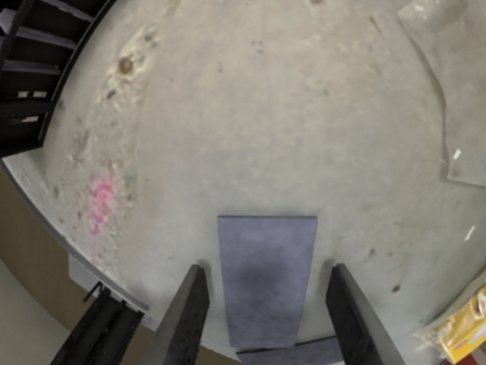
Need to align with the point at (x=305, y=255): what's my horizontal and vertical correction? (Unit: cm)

Right: 1.9 centimetres; up: 1.2 centimetres.

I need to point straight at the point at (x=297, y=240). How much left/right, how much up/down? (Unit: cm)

Right: 1.4 centimetres; up: 2.1 centimetres.

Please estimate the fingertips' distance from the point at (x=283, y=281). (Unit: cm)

Approximately 1.4 centimetres.

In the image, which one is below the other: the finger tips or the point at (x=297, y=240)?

The finger tips.

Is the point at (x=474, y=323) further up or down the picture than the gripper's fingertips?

Down.

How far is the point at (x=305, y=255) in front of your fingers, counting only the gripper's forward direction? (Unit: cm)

Approximately 1.0 centimetres.

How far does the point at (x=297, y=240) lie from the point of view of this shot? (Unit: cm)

Approximately 10.3 centimetres.

